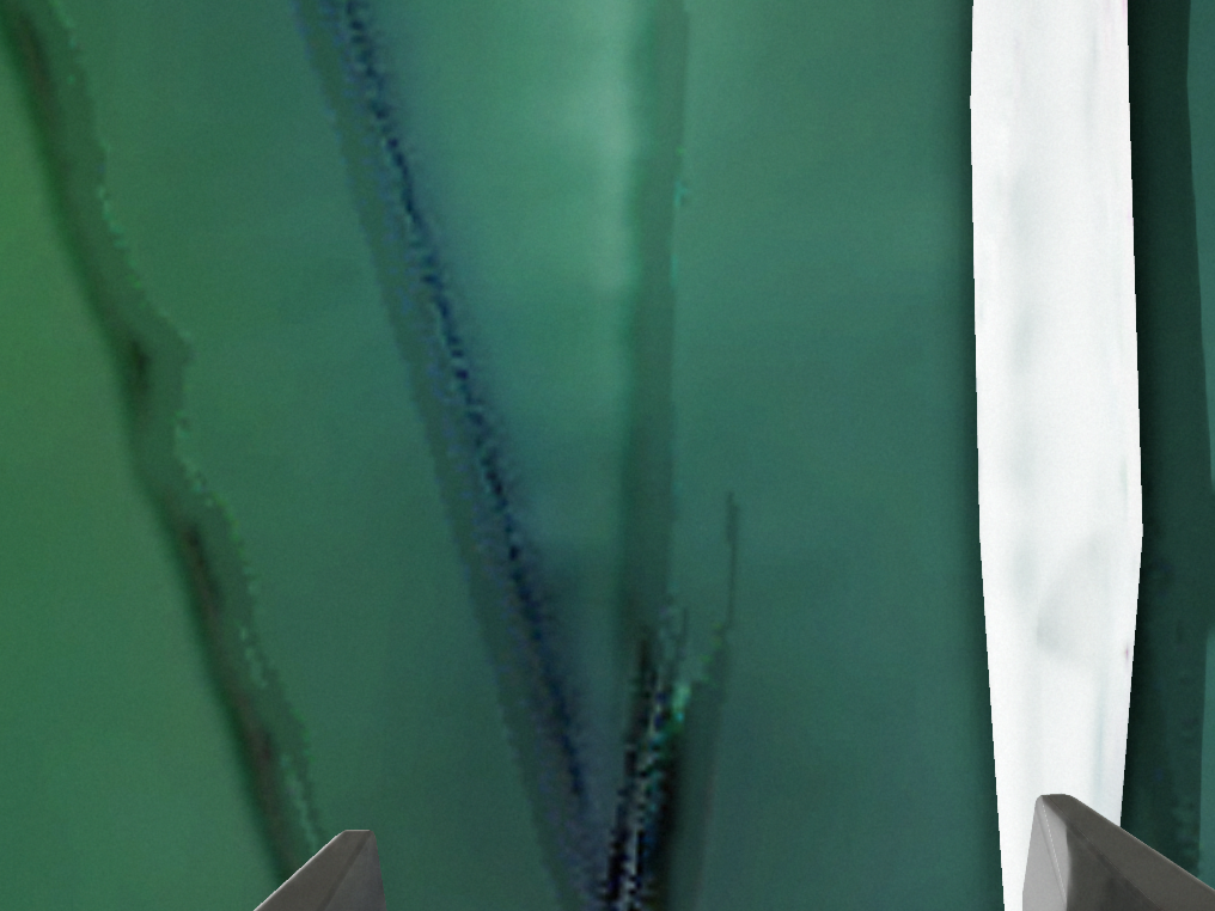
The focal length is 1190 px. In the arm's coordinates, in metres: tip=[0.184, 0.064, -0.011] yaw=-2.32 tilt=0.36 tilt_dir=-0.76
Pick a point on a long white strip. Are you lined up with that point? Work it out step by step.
Long white strip: at (1072, 37)
Where the gripper would land: (679, 673)
Error right in the image ≈ 0.056 m
Error up in the image ≈ 0.091 m
Image right, in the arm's axes = (cos(yaw), sin(yaw)) = (cos(-2.32), sin(-2.32)) = (-0.681, -0.732)
Image up, in the arm's axes = (-sin(yaw), cos(yaw)) = (0.732, -0.681)
Move = error right · image right + error up · image up = 0.056 · (-0.681, -0.732) + 0.091 · (0.732, -0.681) = (0.028, -0.103) m
Target = tip + move = (0.184, 0.064) + (0.028, -0.103) = (0.212, -0.039) m
Distance to move = √(0.028² + (-0.103)²) = 0.107 m
Lined up (within 0.02 m)? 0.107 ≥ 0.02, so no
